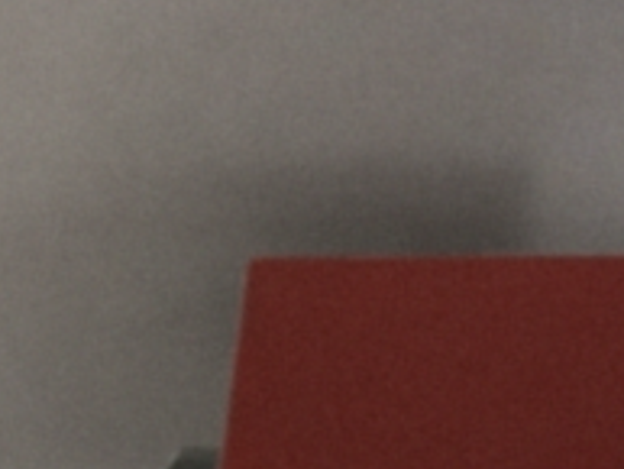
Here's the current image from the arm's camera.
* **the point at <244, 114> depth estimate:** 15.1 centimeters
* **the point at <318, 98> observed depth:** 15.0 centimeters
* **the point at <244, 114> / the point at <92, 66> distance:** 1.6 centimeters
* **distance between the point at <434, 37> and the point at <312, 276>:** 3.1 centimeters
* **the point at <476, 299> z-depth:** 12.6 centimeters
* **range to the point at <92, 66>:** 14.9 centimeters
* **the point at <434, 37> depth (from camera):** 14.5 centimeters
* **real distance the point at <318, 98> to the point at <402, 153>:** 1.1 centimeters
